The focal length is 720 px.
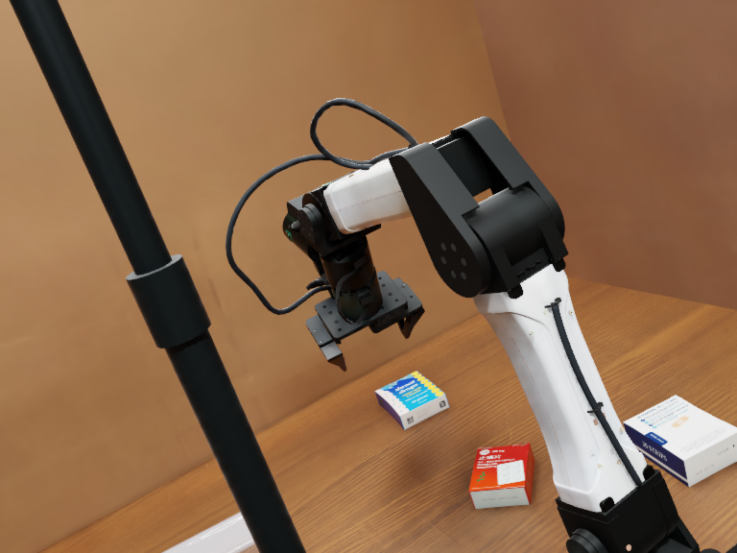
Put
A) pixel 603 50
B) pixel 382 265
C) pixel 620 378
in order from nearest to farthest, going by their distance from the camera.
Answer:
pixel 620 378 → pixel 603 50 → pixel 382 265

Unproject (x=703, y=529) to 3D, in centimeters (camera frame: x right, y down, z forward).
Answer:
(34.6, 26.1, 74.2)

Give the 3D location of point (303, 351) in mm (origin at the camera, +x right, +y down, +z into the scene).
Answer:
(-115, 134, 1275)

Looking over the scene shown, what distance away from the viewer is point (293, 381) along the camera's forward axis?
1273mm

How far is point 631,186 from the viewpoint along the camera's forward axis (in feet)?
3.934

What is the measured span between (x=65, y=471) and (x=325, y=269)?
2.014ft

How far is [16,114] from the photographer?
1044 millimetres

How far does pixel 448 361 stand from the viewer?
1.275 meters

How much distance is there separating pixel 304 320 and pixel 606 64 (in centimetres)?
65.2

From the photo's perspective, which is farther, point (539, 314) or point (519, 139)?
point (519, 139)

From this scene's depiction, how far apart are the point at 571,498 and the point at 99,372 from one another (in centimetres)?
80.3

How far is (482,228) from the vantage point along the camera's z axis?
536 millimetres

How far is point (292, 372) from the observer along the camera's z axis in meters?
1.270

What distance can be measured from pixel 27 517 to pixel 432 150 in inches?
36.64

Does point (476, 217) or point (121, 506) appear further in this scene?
point (121, 506)

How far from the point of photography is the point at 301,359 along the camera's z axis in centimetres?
127.5

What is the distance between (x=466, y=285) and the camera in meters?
0.554
